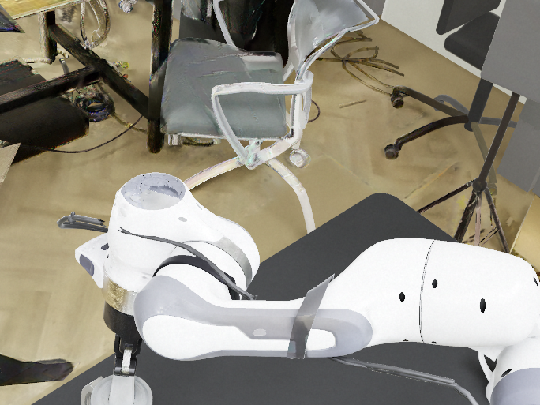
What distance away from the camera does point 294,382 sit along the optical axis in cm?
150.6

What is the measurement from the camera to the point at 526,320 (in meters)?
0.79

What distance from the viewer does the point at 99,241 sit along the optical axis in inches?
40.89

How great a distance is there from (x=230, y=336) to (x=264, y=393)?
0.67 m

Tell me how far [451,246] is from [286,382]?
75.4 cm

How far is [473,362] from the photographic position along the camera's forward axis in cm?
160.0

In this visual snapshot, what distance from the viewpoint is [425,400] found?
151.5cm

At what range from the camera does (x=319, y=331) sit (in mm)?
813

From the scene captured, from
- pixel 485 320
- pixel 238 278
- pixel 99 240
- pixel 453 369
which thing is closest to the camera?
pixel 485 320

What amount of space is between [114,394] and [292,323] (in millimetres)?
444

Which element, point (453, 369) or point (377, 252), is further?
point (453, 369)

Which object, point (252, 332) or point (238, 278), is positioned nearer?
point (252, 332)

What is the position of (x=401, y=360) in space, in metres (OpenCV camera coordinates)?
(0.259, 0.312, 1.579)

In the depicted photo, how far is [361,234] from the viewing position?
1.83m

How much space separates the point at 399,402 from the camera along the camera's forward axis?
4.936 ft

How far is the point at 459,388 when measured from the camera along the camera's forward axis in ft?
2.59

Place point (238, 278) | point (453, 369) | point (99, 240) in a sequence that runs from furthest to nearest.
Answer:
point (453, 369), point (99, 240), point (238, 278)

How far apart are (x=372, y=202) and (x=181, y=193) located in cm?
106.3

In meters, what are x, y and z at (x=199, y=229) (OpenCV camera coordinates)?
(-0.079, 0.030, 0.910)

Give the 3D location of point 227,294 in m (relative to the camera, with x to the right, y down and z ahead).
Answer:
(-0.046, 0.100, 0.885)

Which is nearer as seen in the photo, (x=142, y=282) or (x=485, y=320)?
(x=485, y=320)

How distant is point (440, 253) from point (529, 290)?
94 millimetres

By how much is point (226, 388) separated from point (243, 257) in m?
0.62
